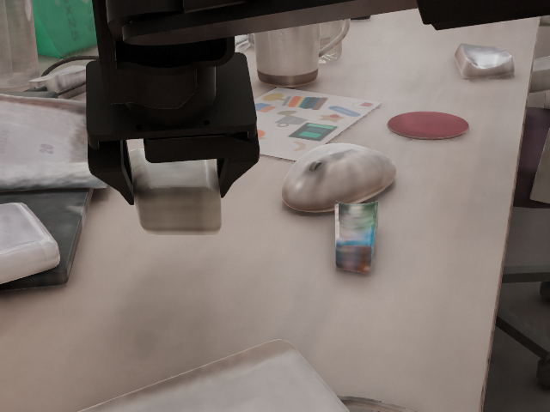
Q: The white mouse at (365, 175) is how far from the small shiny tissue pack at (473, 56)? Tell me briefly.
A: ~18 inches
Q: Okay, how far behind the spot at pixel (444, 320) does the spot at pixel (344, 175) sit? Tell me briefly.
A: Looks like 6 inches.
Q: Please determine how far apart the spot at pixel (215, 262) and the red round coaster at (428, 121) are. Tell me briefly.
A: Around 15 inches.
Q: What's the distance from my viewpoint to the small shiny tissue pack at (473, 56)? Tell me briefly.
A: Maybe 46 inches.
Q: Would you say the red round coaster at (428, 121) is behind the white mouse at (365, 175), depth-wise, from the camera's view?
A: yes
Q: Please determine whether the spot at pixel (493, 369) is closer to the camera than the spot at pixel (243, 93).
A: no
